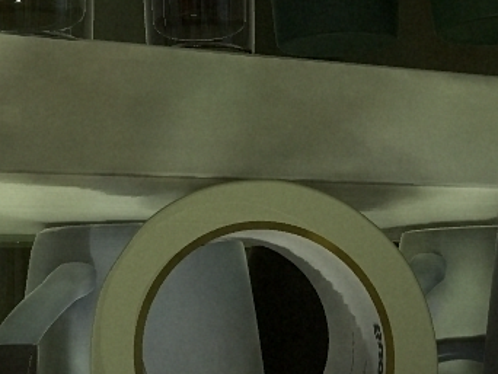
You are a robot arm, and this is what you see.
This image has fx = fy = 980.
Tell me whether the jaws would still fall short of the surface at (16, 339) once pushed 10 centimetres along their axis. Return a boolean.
false
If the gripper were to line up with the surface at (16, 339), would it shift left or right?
left
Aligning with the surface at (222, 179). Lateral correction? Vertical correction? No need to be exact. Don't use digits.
left by one centimetre / up by three centimetres
